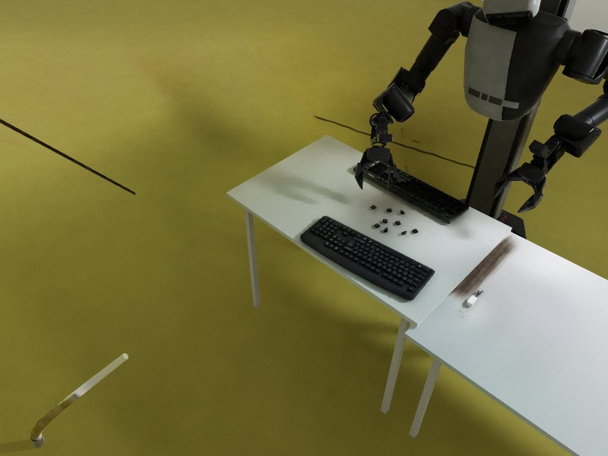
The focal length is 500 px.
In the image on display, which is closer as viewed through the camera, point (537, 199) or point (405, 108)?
point (537, 199)

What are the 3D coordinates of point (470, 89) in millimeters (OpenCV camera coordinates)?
(592, -493, 1784)

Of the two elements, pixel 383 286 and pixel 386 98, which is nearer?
pixel 383 286

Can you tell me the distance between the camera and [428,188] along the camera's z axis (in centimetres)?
196.3

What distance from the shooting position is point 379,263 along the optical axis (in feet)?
5.420

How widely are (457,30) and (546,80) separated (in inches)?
13.92

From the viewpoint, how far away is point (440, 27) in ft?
5.755

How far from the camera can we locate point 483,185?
7.300ft

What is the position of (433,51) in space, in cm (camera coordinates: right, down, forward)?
(48.1, -65.8, 185.9)

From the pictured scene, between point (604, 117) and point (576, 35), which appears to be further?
point (604, 117)

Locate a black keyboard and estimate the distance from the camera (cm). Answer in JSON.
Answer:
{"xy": [373, 255], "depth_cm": 168.3}

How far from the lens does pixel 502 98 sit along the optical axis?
171.0 cm

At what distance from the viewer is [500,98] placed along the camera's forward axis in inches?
67.44

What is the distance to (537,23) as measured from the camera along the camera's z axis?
1557 mm

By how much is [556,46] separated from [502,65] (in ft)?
0.517

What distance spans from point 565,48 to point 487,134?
57.6 cm

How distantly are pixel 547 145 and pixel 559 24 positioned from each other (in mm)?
371

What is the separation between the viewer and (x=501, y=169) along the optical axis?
6.965 ft
